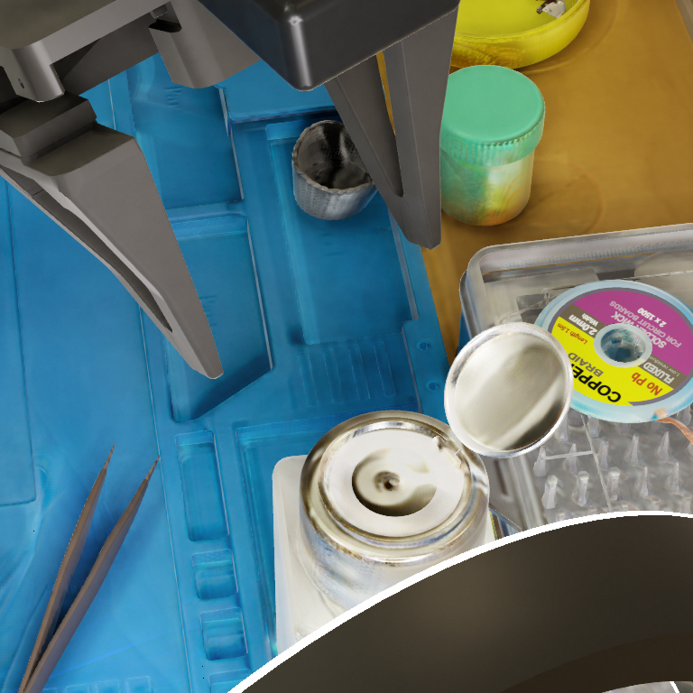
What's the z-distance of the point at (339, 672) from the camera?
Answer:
In camera coordinates, the point at (339, 672) has a depth of 28.1cm.
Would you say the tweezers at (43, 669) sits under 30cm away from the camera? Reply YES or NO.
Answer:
NO.
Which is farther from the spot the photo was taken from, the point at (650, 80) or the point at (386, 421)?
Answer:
Between the point at (386, 421) and the point at (650, 80), the one that lies farther from the camera is the point at (650, 80).
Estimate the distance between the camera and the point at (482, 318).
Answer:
The point at (482, 318) lies at roughly 61.2cm from the camera.
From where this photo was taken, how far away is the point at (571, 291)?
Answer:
Along the camera's viewing axis, the point at (571, 291) is 61.0cm out.
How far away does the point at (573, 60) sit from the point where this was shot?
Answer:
Measured from the camera, the point at (573, 60) is 75.0cm away.
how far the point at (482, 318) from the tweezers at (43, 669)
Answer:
The actual distance between the point at (482, 318) and the tweezers at (43, 669) is close to 15.0cm.
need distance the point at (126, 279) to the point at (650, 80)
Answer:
The estimated distance from the point at (650, 80) to the point at (126, 279) is 25.7cm.
